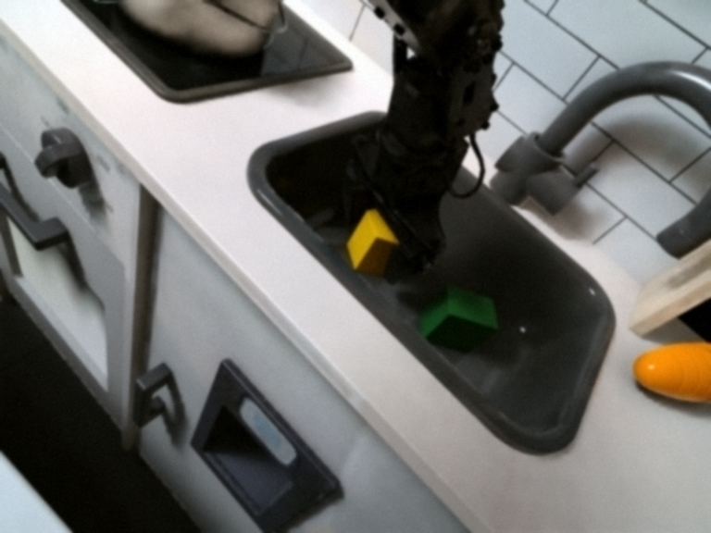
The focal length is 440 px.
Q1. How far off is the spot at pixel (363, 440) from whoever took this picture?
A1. 9.3 inches.

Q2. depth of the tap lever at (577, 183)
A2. 13.0 inches.

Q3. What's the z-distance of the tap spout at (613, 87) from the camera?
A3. 11.2 inches.

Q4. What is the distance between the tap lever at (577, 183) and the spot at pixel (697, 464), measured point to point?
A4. 7.7 inches.

